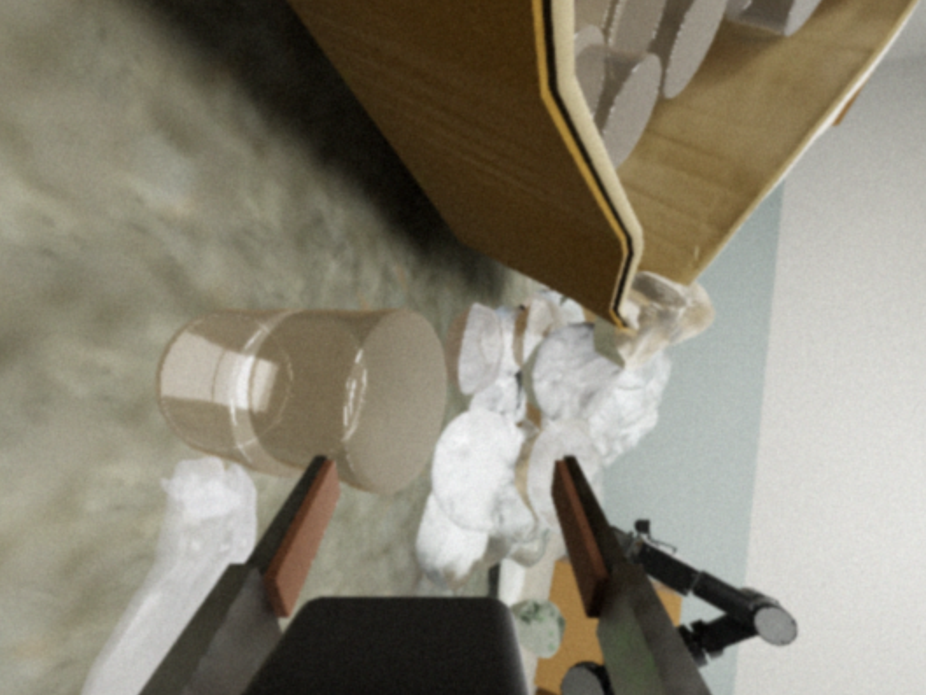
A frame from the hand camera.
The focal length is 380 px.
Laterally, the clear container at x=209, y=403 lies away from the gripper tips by 0.114 metres left.
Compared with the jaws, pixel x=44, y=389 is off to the left.
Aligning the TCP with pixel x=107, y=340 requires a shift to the left.
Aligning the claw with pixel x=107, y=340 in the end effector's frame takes 0.160 metres left and 0.025 metres up.
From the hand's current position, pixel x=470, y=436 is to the right.
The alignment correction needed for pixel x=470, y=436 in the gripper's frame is 0.014 metres right and 0.180 metres down.
